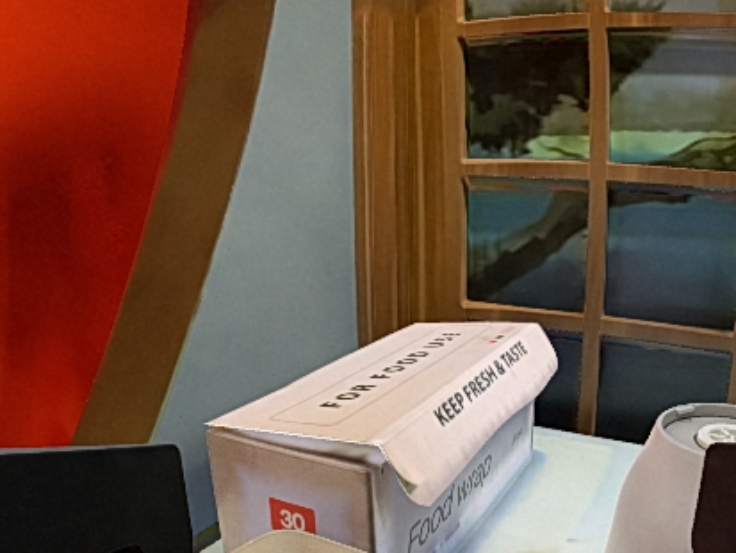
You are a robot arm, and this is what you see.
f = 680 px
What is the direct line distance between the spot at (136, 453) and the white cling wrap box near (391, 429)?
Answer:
363 mm
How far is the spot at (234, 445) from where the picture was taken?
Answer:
451 mm
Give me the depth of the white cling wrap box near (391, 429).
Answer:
417 mm
